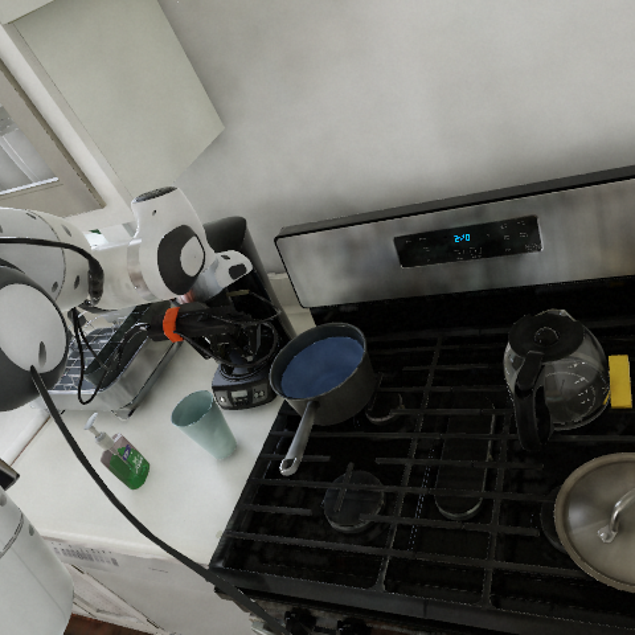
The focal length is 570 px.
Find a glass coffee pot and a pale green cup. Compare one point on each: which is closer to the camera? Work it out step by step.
Glass coffee pot: pixel (569, 405), depth: about 81.7 cm
Pale green cup: pixel (212, 438), depth: about 108.9 cm
Depths: 81.7 < 108.9
Answer: glass coffee pot
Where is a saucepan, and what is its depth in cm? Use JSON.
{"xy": [324, 408], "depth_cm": 100.1}
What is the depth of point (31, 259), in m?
0.51
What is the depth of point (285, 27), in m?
0.97
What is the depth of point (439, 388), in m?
1.02
